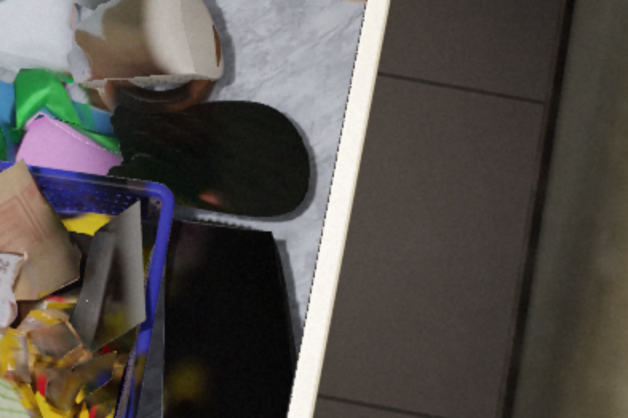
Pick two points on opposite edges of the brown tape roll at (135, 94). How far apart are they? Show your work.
Physical span ≈ 9.2 cm
Edges: (100, 96), (214, 96)
Span in the image = 214 − 100 = 114 px
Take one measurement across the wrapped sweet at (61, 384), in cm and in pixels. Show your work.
Physical span ≈ 3.3 cm
Edges: (51, 405), (70, 367)
Span in the image = √((70 − 51)² + (405 − 367)²) = 42 px
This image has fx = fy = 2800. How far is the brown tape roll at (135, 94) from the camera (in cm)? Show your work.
Depth = focal length × physical span / span in the image = 2800 × 9.2 / 114 = 226.0 cm
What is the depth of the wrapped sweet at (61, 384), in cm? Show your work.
Depth = focal length × physical span / span in the image = 2800 × 3.3 / 42 = 220.0 cm
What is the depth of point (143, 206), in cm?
218.7
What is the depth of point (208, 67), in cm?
224.6
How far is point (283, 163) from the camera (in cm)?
223.3
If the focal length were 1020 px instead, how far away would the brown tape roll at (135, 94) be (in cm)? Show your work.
Depth = focal length × physical span / span in the image = 1020 × 9.2 / 114 = 82.3 cm
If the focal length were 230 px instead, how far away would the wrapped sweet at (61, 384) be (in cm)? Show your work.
Depth = focal length × physical span / span in the image = 230 × 3.3 / 42 = 18.1 cm
